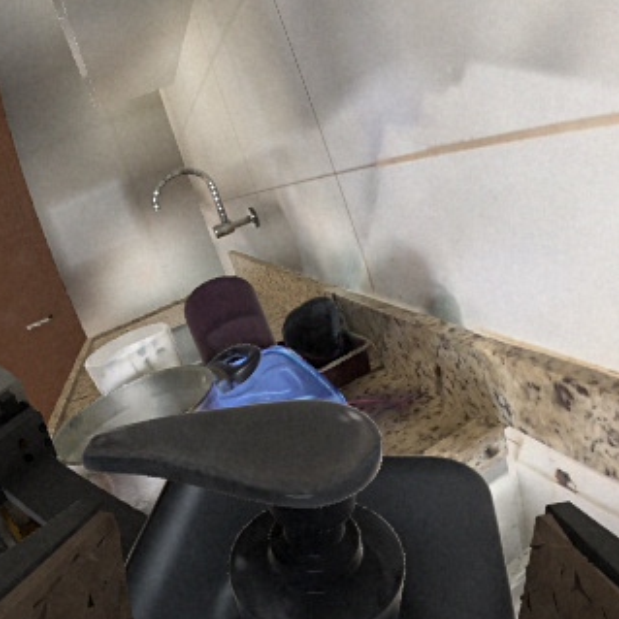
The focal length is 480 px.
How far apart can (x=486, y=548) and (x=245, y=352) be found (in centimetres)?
41.3

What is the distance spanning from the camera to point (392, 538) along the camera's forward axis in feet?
0.244

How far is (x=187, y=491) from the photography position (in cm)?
11.2

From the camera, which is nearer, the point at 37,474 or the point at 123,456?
the point at 123,456

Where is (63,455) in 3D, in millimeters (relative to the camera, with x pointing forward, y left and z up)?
(410, 240, -146)

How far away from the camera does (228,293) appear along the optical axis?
0.718m

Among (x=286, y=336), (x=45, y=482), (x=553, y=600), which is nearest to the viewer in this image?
(x=553, y=600)

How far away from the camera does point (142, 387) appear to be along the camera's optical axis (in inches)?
20.20

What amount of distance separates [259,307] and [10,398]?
0.570m

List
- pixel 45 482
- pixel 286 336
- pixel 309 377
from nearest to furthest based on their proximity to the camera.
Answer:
pixel 45 482 < pixel 309 377 < pixel 286 336

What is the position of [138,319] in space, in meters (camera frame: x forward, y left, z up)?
(1.639, 0.613, -0.042)

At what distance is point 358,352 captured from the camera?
26.17 inches

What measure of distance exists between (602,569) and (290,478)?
0.130ft

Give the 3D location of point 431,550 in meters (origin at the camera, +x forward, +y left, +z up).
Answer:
(0.093, -0.026, -0.053)

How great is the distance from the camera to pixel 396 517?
0.103 metres

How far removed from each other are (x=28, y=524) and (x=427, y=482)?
190 mm

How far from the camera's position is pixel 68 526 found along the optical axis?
2.15 inches

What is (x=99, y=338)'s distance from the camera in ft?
5.261

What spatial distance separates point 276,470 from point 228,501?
0.207 ft

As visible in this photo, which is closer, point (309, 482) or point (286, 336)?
point (309, 482)

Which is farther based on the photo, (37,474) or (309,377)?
(309,377)

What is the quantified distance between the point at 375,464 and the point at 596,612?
3.3cm

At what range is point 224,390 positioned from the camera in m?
0.450
